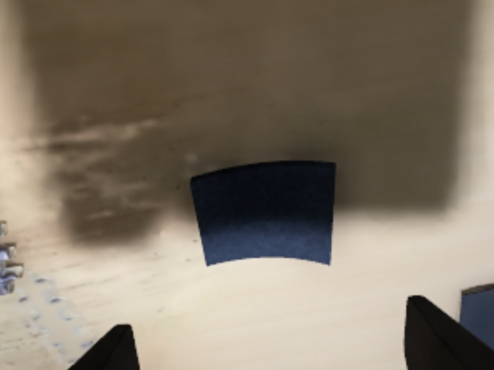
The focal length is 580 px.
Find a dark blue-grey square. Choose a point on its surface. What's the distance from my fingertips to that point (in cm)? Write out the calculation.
Where the fingertips would meet: at (271, 335), depth ≈ 11.3 cm
Dark blue-grey square: at (296, 203), depth ≈ 14.8 cm
Forward = object depth - fingertip depth = 14.8 - 11.3 = 3.5 cm
Right of the fingertips ≈ 0.5 cm
Down from the fingertips ≈ -2.2 cm
Distance = √(forward² + right² + down²) = √(3.5² + 0.5² + (-2.2)²) = 4.2 cm
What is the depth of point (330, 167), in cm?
14.1
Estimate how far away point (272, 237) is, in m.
0.154
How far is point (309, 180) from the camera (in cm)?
14.4
